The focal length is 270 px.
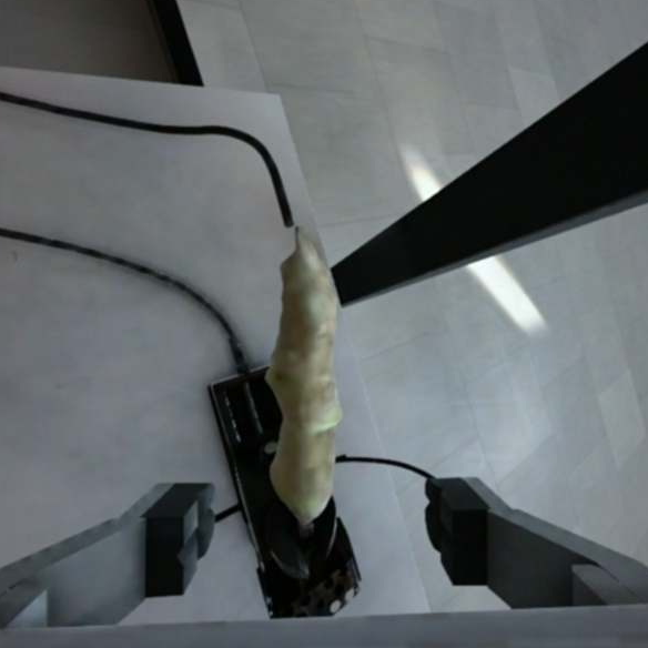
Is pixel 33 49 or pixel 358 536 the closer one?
pixel 358 536

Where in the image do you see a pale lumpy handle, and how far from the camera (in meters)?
[309, 376], 0.148 meters

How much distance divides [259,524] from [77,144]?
333 mm

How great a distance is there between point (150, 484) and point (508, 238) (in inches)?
12.72

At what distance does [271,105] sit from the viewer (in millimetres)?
310

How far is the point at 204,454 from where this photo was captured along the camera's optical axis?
24.9 centimetres

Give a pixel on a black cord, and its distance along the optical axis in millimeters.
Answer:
(201, 130), 207 millimeters

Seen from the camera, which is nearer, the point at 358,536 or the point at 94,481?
the point at 94,481

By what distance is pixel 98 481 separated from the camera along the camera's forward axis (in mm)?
220

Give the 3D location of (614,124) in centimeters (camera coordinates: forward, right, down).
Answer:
(10.6, 11.9, -8.1)

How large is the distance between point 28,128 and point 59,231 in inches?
3.30

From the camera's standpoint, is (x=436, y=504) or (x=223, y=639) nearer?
(x=223, y=639)

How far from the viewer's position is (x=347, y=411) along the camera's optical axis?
1.003 ft

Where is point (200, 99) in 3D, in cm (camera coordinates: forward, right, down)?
(28.2, -12.1, -22.5)

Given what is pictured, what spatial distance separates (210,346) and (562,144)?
278mm

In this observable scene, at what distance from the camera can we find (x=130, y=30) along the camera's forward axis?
97.6 centimetres

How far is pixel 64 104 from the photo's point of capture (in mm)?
240

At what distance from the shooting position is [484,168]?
0.155m

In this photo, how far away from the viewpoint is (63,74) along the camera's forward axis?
9.53 inches
